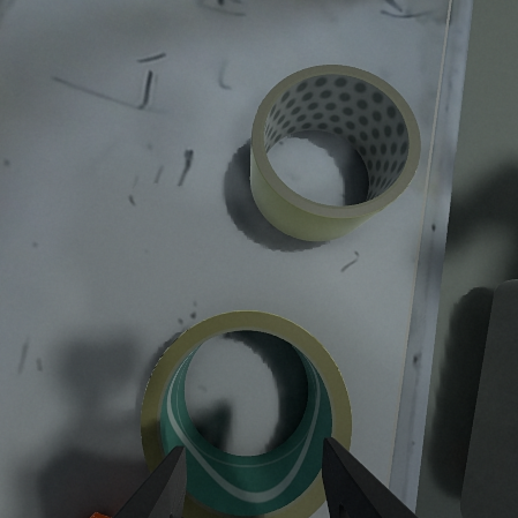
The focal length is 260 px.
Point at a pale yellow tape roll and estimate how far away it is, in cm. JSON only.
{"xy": [361, 105], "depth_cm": 15.7}
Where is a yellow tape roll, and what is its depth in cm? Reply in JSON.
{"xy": [230, 494], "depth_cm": 12.2}
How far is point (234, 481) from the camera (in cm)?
13.1
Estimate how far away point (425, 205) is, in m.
0.18
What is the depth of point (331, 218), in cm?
13.1
